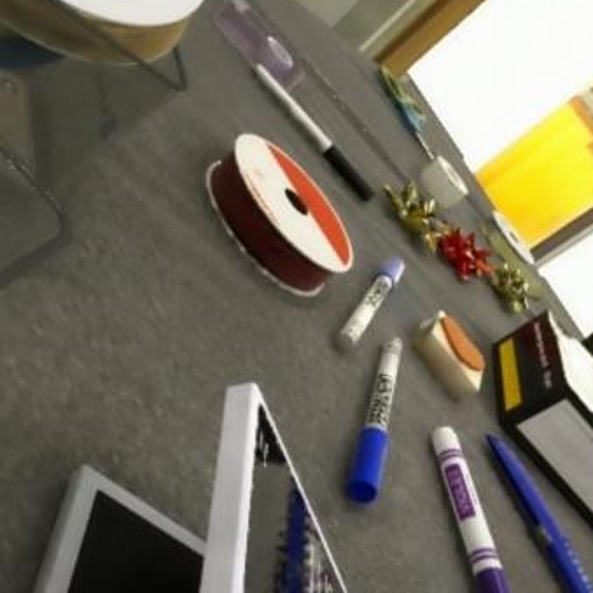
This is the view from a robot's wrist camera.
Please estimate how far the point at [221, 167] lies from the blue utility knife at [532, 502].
Approximately 0.293 m.

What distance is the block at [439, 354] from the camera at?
About 0.526 m.

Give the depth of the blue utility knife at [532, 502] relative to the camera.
The blue utility knife at [532, 502] sits about 0.501 m away.

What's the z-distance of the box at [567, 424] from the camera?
About 0.565 m.

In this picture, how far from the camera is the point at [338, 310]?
The camera is 0.472 m from the point at [338, 310].

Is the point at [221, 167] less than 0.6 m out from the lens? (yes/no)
yes

